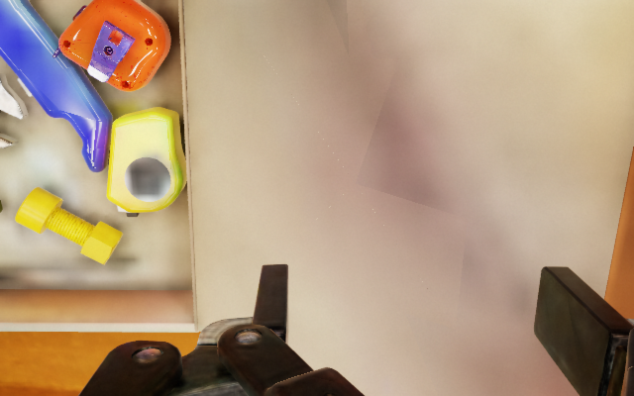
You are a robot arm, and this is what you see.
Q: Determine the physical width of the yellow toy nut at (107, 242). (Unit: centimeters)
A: around 1.8 cm
